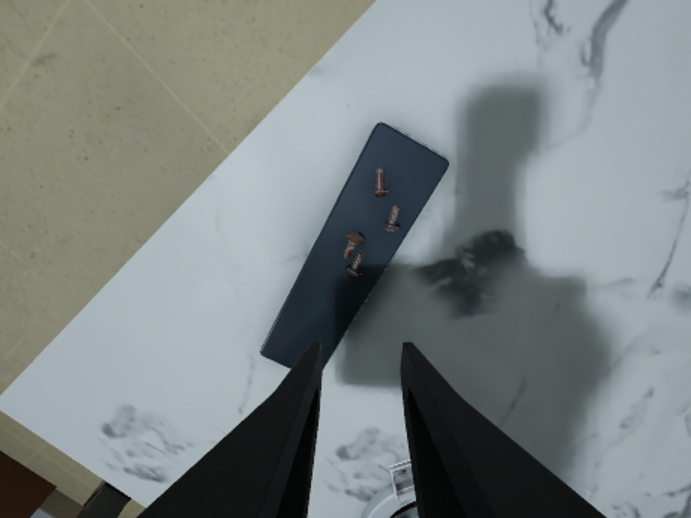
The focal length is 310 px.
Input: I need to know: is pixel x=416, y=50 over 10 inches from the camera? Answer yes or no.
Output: No.
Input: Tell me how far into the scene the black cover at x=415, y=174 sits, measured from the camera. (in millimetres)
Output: It's 119 millimetres away.
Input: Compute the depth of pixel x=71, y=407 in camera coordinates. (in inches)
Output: Maybe 7.1 inches.
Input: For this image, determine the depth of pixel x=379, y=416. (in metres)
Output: The camera is 0.175 metres from pixel x=379, y=416.
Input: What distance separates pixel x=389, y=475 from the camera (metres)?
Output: Around 0.191 metres.
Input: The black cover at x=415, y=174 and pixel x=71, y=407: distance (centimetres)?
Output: I'd say 23.6 centimetres.
